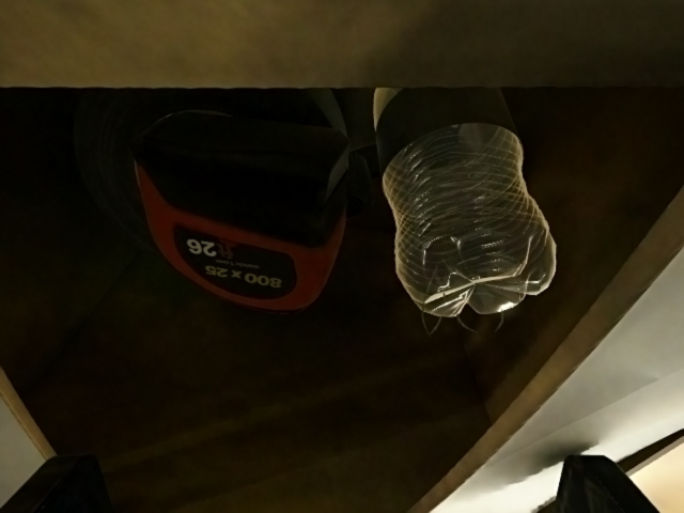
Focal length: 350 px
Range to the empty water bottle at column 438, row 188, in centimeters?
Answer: 13.5 centimeters
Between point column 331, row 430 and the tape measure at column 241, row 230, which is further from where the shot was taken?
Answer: point column 331, row 430
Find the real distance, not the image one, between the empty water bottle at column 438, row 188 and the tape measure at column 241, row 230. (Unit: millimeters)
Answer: 76 millimeters
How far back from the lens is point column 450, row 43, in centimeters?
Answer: 3.3 centimeters
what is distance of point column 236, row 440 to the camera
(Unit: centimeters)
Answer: 16.3 centimeters
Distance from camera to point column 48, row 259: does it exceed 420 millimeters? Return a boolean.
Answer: false
